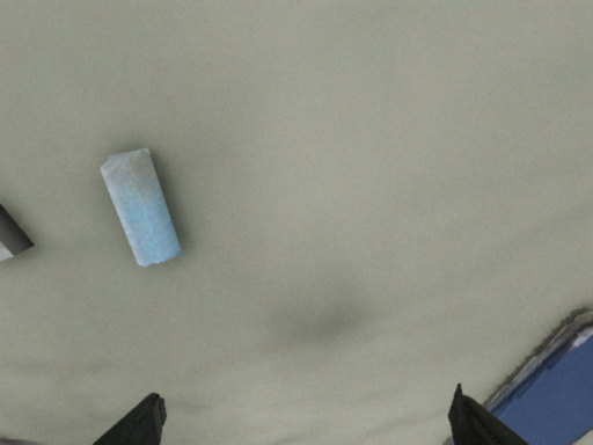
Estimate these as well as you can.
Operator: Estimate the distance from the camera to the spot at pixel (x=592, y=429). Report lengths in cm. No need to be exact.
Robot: 18 centimeters
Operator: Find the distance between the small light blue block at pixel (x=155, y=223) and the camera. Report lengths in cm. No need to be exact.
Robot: 12 centimeters
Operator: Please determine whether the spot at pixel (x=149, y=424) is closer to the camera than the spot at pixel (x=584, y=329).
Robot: yes
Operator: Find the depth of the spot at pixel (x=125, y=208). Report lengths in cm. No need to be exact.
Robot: 11 centimeters
